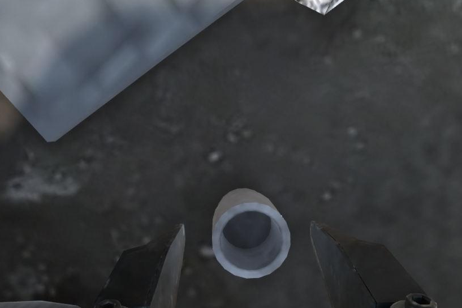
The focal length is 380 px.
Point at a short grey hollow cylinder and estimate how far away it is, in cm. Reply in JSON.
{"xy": [241, 246], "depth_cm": 15.4}
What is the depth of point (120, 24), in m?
0.15
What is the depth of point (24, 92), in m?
0.16
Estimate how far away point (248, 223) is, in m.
0.15
